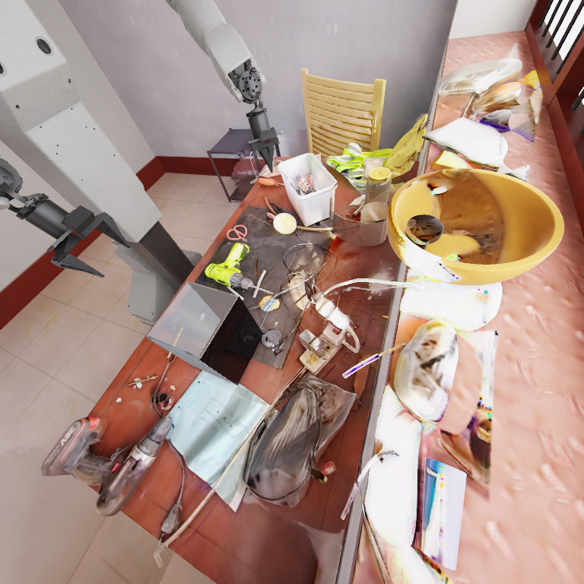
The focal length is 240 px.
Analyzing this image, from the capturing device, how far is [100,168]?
74.7 centimetres

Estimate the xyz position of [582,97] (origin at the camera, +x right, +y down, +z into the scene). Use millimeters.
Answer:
(697, -467, 577)

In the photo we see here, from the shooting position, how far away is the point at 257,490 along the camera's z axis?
46.4cm

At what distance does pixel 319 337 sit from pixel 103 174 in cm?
83.7

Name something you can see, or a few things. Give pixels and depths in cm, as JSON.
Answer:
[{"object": "yellow bowl-shaped shell", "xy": [491, 230], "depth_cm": 46.5}, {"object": "transparent box", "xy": [205, 322], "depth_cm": 65.8}, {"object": "light blue paper sheet", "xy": [211, 420], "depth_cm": 56.7}, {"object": "plastic bag", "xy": [300, 439], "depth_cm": 47.9}, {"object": "white slab", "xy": [460, 131], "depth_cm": 63.6}, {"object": "cordless drill", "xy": [137, 458], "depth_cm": 50.7}]

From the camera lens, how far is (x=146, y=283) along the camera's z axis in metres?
1.273

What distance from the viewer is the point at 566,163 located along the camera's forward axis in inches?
21.13

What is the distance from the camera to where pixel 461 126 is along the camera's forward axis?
0.649m

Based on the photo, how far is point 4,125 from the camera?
1.933ft

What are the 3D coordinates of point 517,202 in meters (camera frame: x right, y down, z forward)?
(0.420, -0.166, 0.447)

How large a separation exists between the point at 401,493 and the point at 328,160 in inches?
42.10

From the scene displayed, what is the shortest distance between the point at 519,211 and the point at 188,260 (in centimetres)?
118.7

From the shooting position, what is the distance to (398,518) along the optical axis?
27.9 centimetres

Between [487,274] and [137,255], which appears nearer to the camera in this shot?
[487,274]

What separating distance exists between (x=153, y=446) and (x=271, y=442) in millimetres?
265

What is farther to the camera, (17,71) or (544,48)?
(544,48)

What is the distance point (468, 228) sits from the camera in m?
0.478
